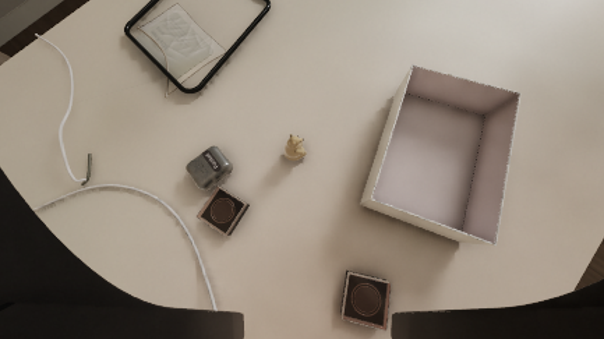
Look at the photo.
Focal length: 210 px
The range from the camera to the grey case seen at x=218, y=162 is 0.249 m.
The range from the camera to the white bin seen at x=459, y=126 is 0.264 m.
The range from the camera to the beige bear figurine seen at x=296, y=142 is 0.229 m.
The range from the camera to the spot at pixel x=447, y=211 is 0.238 m.
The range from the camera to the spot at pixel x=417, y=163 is 0.255 m.
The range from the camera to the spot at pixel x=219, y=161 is 0.249 m.
